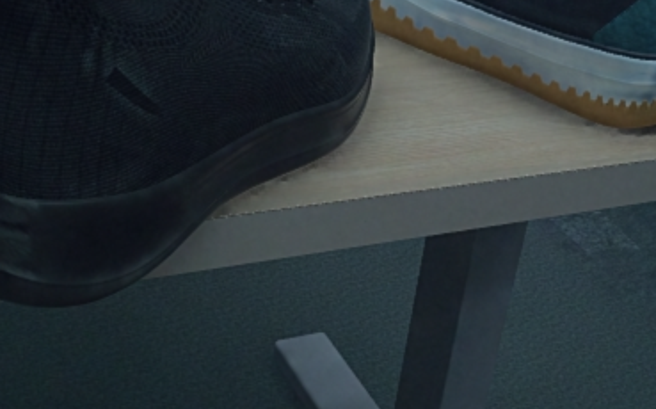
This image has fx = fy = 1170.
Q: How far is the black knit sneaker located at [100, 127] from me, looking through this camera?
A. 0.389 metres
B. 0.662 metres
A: A. 0.389 metres
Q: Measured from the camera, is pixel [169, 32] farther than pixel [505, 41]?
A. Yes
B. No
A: B. No
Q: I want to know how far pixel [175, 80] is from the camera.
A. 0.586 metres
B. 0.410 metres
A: B. 0.410 metres
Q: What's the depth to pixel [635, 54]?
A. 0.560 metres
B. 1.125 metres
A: A. 0.560 metres
